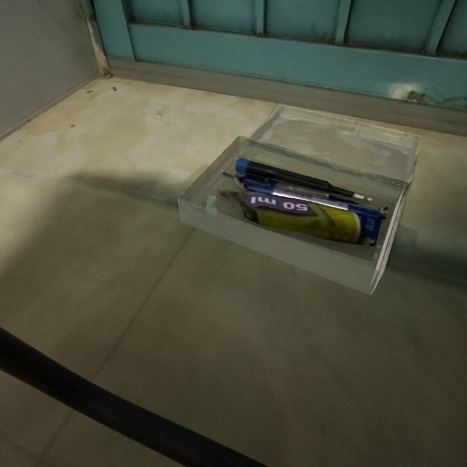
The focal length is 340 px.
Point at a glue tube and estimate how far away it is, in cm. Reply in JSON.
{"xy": [348, 226], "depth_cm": 28.0}
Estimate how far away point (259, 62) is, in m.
0.432
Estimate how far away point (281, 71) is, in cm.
42.9
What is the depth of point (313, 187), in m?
0.317
